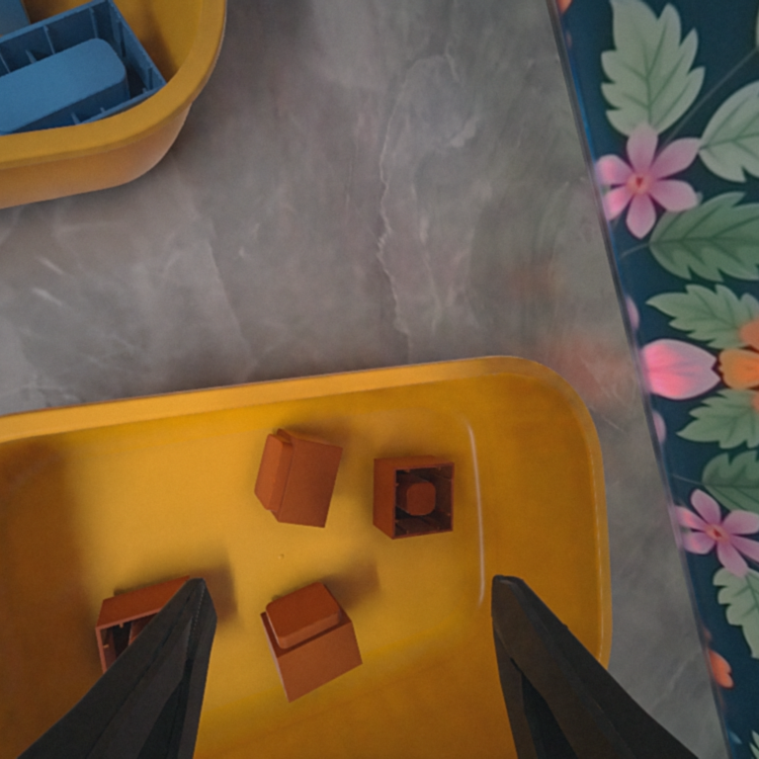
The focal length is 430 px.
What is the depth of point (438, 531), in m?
0.196
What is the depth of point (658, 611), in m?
0.293
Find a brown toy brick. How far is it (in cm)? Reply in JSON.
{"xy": [416, 493], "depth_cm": 19.4}
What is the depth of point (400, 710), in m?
0.194
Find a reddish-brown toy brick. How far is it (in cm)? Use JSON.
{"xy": [304, 625], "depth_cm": 17.0}
